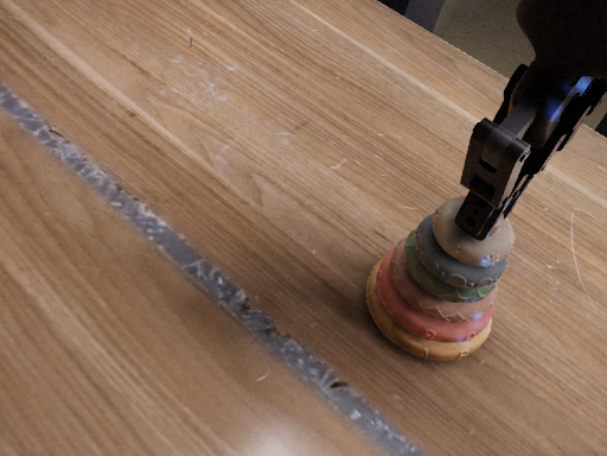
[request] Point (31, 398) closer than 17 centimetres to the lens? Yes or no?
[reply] no
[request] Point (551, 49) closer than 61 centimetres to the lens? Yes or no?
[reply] yes
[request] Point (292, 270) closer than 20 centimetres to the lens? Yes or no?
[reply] no
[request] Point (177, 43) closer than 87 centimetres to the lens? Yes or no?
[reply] yes
